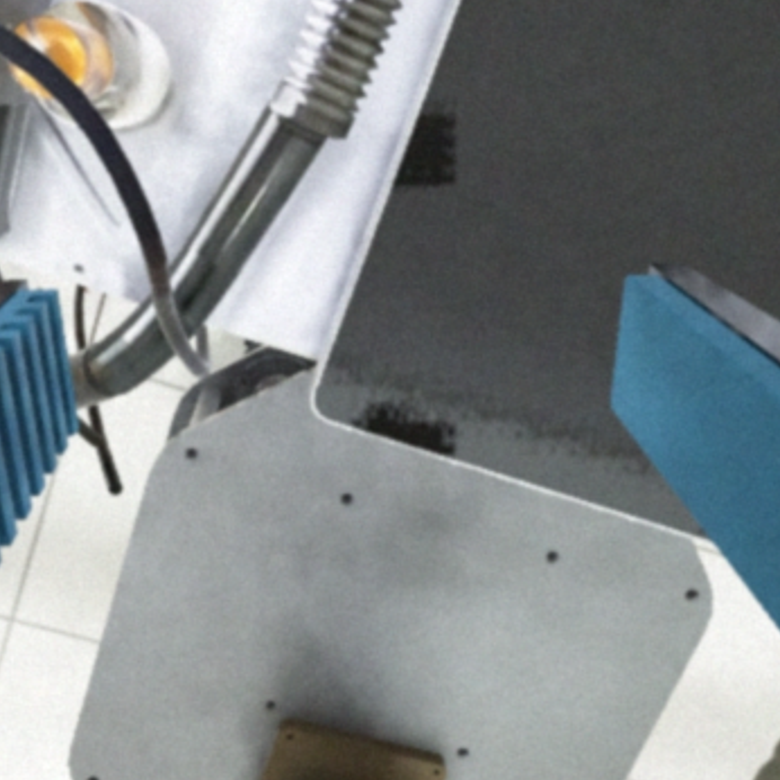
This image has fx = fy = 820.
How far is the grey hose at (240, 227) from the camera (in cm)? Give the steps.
Physical size ≈ 1.8 cm
Edge pixels: (205, 205), (261, 240)
Size in the image = √((261 − 205)² + (240 − 205)²) = 66 px
Depth = focal length × physical size / size in the image = 820 × 1.8 / 66 = 22.4 cm
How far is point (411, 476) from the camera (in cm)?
71.3
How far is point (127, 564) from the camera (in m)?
0.729
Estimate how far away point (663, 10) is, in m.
0.223
